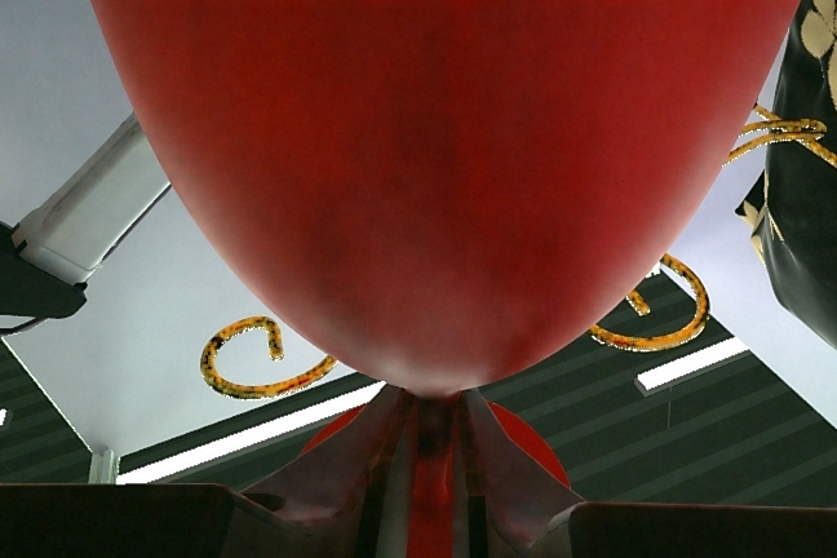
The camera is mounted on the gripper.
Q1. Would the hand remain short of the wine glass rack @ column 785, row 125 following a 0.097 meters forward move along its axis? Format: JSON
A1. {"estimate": true}

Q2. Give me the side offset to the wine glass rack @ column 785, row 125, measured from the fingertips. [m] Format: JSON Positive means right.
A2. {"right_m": 0.160}

